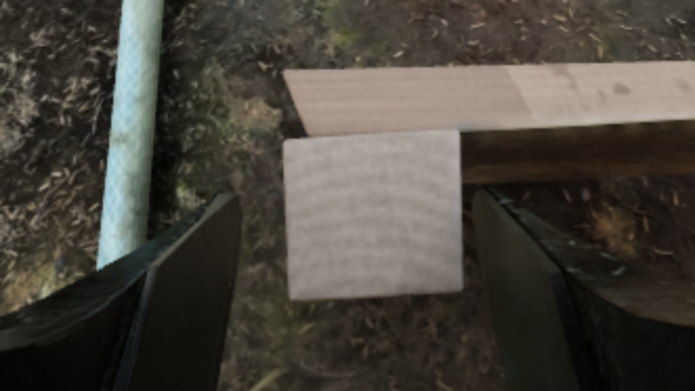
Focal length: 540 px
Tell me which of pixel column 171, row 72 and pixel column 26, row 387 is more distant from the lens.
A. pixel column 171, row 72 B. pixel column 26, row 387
A. pixel column 171, row 72
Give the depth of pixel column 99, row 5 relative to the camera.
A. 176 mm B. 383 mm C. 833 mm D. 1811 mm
B. 383 mm
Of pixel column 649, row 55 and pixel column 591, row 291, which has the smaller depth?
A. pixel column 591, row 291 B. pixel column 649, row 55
A. pixel column 591, row 291
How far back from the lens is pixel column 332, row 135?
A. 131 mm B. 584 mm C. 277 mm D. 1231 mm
A. 131 mm
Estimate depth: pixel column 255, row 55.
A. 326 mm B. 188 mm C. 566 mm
A. 326 mm
